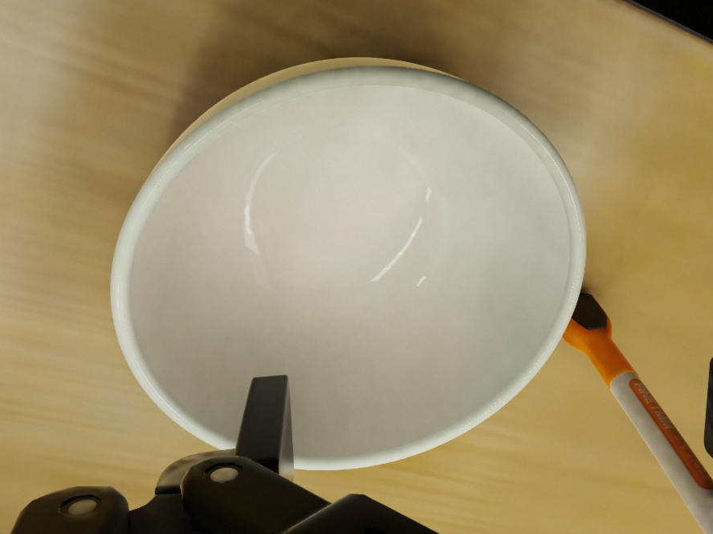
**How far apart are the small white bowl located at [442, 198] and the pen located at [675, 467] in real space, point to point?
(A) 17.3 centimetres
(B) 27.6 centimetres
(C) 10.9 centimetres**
(C)

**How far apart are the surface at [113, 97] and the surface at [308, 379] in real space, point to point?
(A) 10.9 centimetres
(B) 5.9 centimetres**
(A)

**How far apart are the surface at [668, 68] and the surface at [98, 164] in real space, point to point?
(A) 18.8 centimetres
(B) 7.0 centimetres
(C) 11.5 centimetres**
(A)

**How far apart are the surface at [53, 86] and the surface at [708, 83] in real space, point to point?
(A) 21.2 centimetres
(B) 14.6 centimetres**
(A)

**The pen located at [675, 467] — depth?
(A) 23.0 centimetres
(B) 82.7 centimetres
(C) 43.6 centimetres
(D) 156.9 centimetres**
(A)

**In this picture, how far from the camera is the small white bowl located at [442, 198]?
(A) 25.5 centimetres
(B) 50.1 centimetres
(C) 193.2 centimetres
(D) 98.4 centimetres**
(A)

